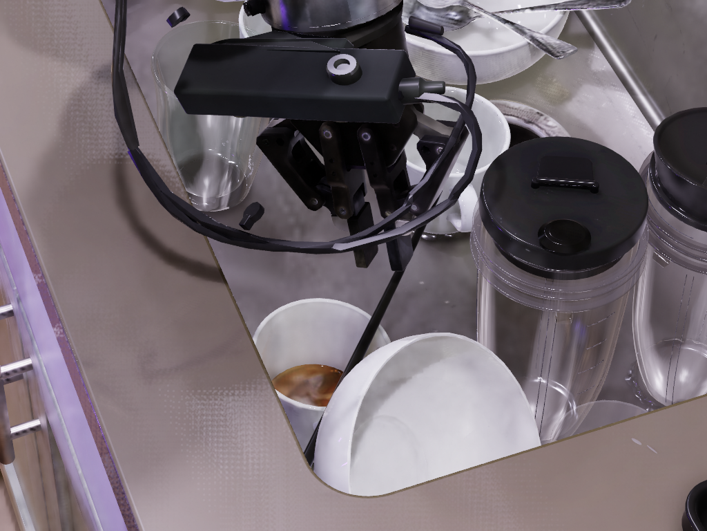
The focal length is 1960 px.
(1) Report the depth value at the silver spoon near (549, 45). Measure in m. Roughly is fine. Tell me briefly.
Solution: Roughly 1.4m from the viewpoint.
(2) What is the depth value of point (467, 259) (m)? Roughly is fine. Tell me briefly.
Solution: It's about 1.4m away.
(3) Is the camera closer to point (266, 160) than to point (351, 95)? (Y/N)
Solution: N
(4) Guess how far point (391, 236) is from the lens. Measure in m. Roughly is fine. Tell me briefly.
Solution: Depth: 1.0m.
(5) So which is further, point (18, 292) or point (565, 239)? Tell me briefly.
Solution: I think point (18, 292).
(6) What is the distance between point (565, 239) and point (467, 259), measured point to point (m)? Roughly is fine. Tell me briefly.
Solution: Roughly 0.3m.
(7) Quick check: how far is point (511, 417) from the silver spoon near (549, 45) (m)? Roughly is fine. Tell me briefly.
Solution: The distance is about 0.3m.
